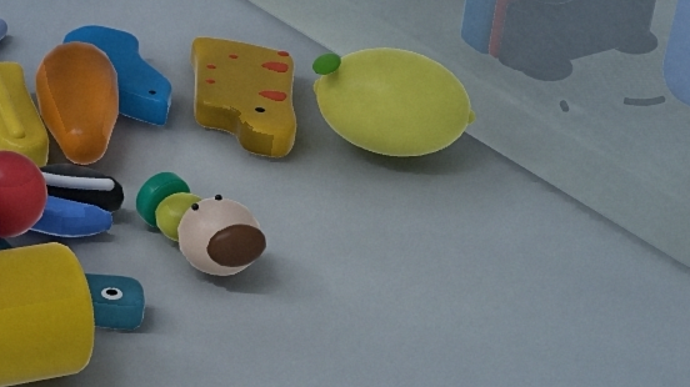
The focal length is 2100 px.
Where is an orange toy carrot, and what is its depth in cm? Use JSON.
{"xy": [63, 79], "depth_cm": 78.1}
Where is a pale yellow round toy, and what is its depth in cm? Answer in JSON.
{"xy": [409, 121], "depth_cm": 79.0}
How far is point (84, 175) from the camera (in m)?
0.742
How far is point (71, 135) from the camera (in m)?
0.763
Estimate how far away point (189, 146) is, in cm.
80.4
